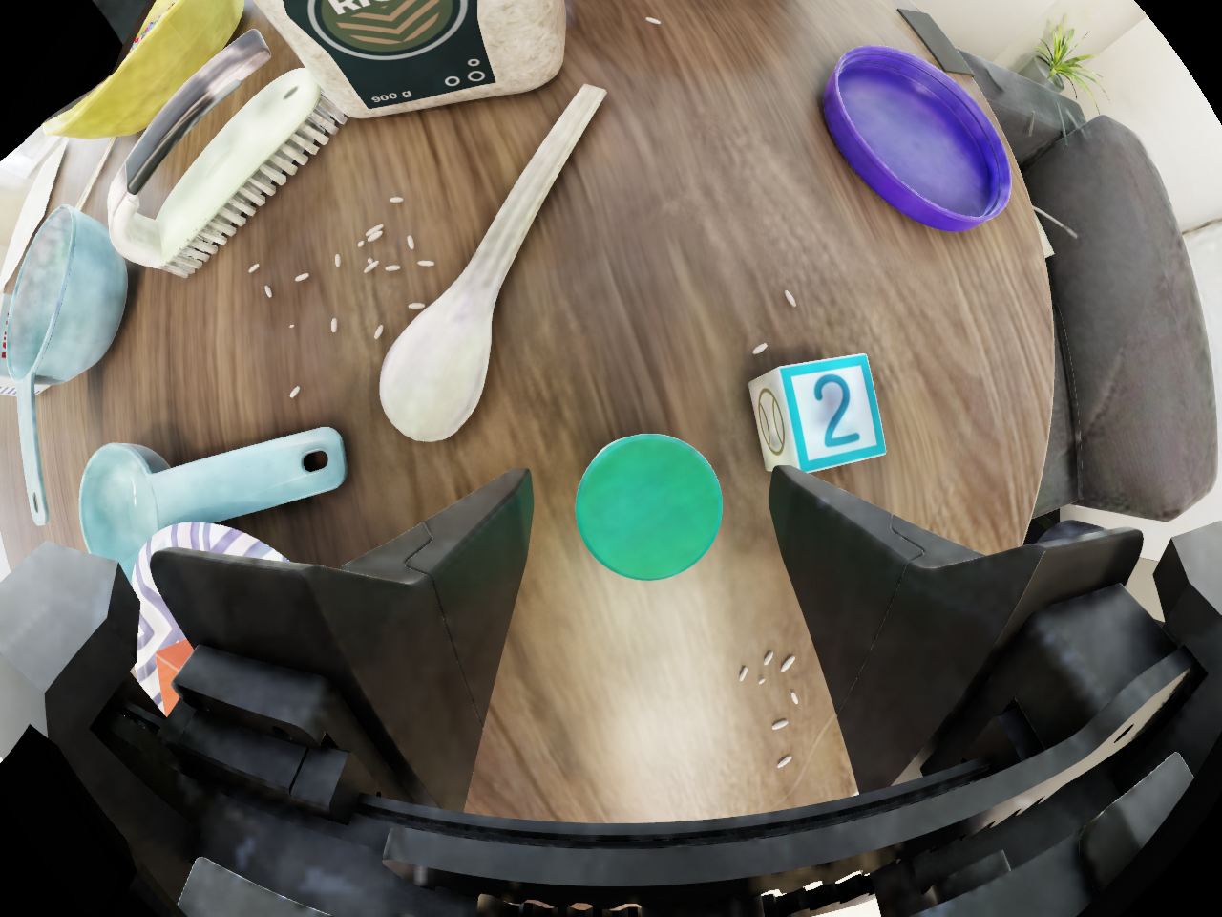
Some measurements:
Hey, how wide's the green cylinder block at column 635, row 480?
My estimate is 2.9 cm.
How far does the purple lid at column 884, row 139 lie from the point of view of this shot?
Depth: 14.9 cm.
Quick one: the small teal measuring cup at column 121, row 473 or the green cylinder block at column 635, row 480, which is farther out from the camera?
I'd go with the small teal measuring cup.
I need to know which is nearer the camera, the wooden spoon at column 425, row 388 or the toy alphabet block at column 839, row 400.
The toy alphabet block is closer.
